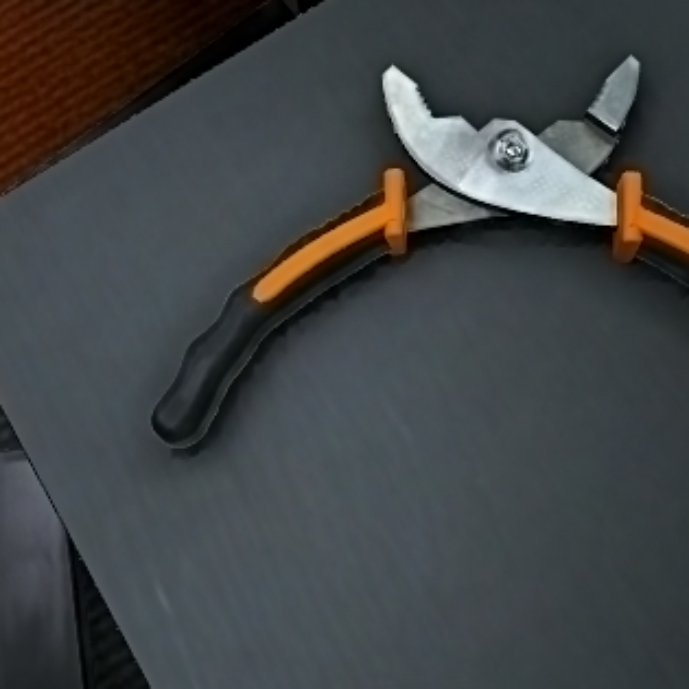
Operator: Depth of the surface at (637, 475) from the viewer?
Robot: 0.325 metres.
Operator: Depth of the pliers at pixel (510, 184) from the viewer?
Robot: 0.331 metres.
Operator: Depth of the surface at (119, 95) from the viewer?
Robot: 1.154 metres.
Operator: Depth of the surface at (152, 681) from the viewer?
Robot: 0.324 metres.
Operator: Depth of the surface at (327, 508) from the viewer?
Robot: 0.330 metres.
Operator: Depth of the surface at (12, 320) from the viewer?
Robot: 0.348 metres.
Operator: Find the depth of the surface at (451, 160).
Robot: 0.334 metres.
